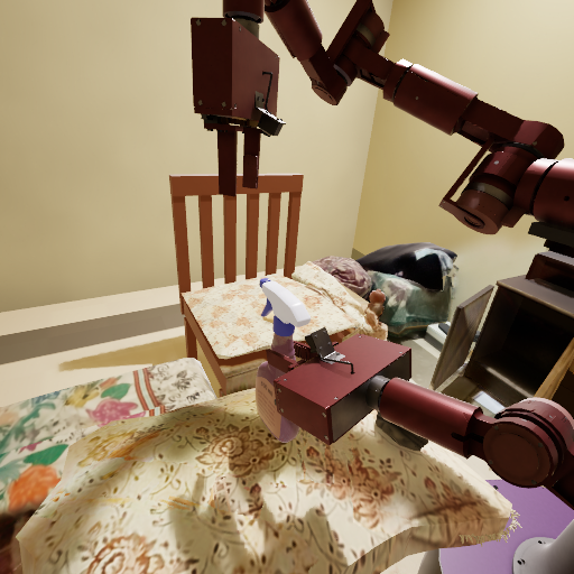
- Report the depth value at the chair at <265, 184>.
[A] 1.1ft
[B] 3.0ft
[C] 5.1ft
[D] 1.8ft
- [C]
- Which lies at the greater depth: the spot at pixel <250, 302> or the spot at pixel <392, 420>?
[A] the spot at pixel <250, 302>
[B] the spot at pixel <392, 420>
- [A]
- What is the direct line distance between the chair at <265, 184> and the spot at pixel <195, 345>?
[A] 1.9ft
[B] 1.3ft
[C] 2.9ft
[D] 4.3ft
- [C]
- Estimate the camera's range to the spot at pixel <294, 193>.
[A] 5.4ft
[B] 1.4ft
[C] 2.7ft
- [A]
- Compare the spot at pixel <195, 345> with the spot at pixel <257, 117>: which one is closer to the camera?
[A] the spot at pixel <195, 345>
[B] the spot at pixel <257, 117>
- [B]
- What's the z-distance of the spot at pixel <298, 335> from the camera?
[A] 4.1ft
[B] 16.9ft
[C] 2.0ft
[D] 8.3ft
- [A]
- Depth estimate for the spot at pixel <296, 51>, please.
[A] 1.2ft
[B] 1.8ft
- [B]
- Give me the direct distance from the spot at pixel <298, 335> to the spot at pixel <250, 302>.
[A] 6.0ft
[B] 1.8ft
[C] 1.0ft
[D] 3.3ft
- [C]
